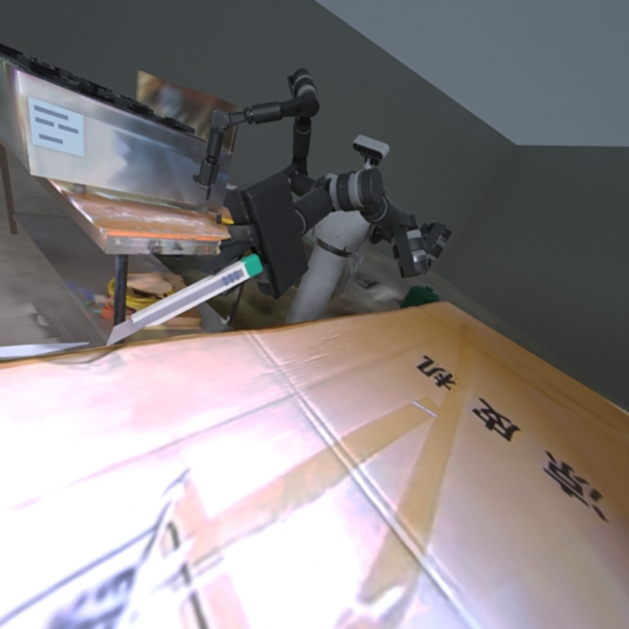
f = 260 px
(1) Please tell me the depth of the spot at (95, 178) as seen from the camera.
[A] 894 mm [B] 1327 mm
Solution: A
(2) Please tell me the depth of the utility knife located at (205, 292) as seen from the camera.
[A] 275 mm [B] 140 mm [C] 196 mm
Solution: A
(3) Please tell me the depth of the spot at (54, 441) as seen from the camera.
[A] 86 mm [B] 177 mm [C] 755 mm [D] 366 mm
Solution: B
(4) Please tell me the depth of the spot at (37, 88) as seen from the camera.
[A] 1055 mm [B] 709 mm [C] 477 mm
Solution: B
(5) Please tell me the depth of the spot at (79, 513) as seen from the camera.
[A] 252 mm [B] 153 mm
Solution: B
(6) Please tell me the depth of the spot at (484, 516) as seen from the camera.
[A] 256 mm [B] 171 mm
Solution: A
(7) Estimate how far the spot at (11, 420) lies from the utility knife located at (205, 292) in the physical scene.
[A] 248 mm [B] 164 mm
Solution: B
